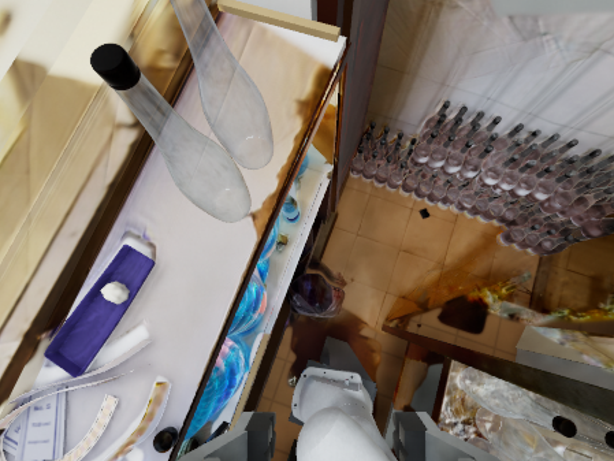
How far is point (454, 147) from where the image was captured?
4.760 ft

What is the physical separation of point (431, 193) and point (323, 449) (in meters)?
1.693

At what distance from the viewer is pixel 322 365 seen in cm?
69.5

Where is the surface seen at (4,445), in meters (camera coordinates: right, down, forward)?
(-0.480, 0.357, 0.415)

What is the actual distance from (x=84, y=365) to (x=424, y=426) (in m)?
0.571

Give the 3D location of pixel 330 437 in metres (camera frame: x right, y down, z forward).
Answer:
(0.039, 0.306, 0.337)

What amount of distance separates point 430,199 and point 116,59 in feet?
5.972

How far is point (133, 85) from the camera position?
0.253m

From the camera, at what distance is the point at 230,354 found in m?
0.842

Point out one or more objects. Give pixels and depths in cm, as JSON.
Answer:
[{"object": "printed label sheets", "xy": [38, 424], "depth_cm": 41.9}, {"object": "bottle", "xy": [245, 136], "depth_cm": 42.9}, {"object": "purple tray", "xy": [97, 318], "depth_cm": 46.8}]

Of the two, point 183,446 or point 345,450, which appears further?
point 183,446

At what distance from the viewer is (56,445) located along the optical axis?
0.407 metres

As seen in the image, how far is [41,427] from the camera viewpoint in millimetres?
417

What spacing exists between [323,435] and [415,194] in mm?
1722

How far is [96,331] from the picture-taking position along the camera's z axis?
0.461 meters

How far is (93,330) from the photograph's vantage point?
46.2 centimetres
